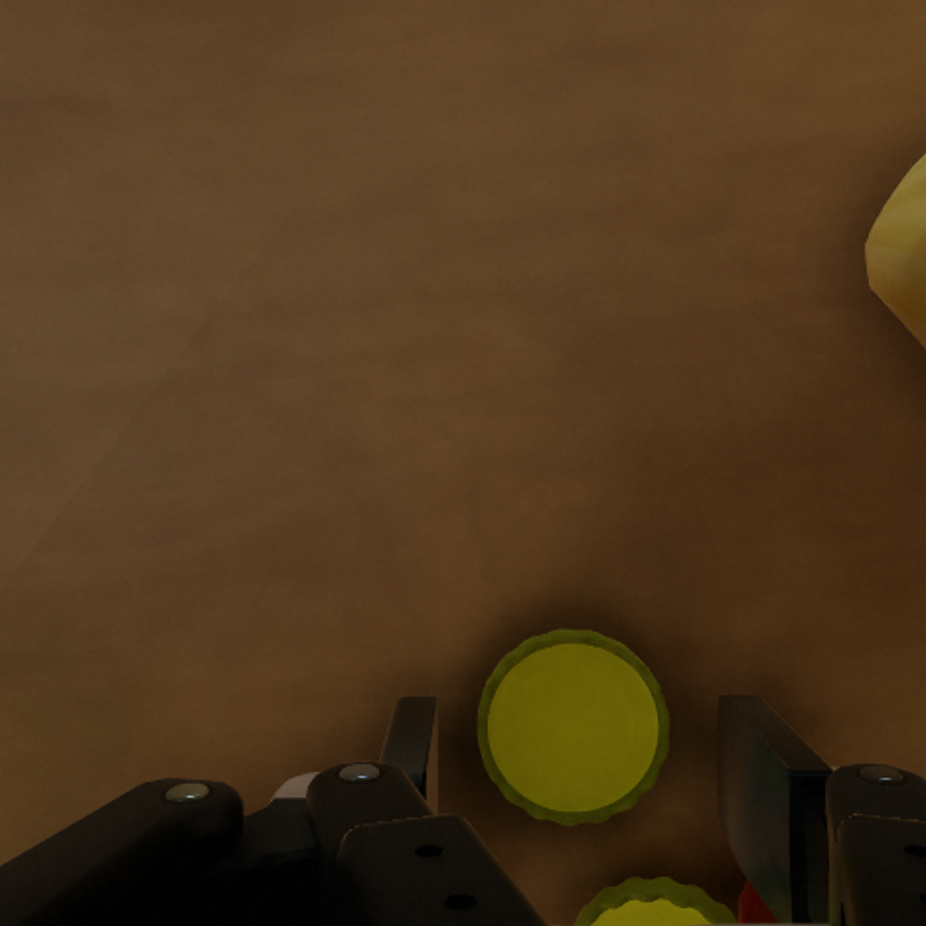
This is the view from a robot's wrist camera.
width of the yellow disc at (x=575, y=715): 3.1 centimeters
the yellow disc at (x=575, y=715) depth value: 15.4 centimeters
